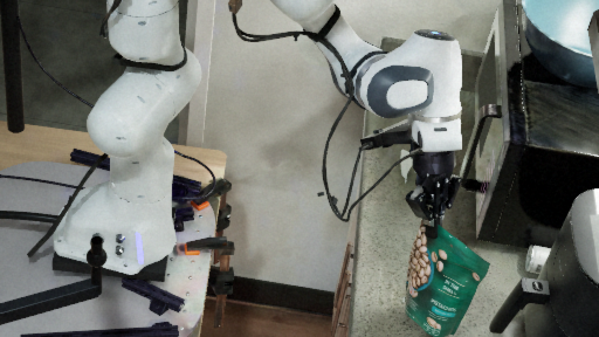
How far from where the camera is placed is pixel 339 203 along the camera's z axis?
2.893 m

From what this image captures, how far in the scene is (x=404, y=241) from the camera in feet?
7.266

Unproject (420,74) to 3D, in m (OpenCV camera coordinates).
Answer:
(0.191, -0.148, 1.796)

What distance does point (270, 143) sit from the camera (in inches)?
109.53

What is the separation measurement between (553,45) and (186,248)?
2.554 ft

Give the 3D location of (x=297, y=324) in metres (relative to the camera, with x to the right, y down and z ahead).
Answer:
(-0.005, 0.431, 3.151)

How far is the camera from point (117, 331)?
6.504ft

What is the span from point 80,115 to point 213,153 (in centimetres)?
138.7

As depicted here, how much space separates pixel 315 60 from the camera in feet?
8.524

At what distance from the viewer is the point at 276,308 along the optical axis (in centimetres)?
318.4

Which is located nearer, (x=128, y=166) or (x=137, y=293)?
(x=128, y=166)

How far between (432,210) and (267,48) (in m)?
0.782

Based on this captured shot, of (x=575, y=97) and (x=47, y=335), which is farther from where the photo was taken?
(x=575, y=97)

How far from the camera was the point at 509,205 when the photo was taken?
213.8cm

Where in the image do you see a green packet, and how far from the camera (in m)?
[433, 293], 1.987 m

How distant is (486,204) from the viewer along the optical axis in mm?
2155

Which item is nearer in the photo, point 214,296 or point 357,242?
point 357,242

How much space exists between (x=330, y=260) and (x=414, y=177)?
0.737 m
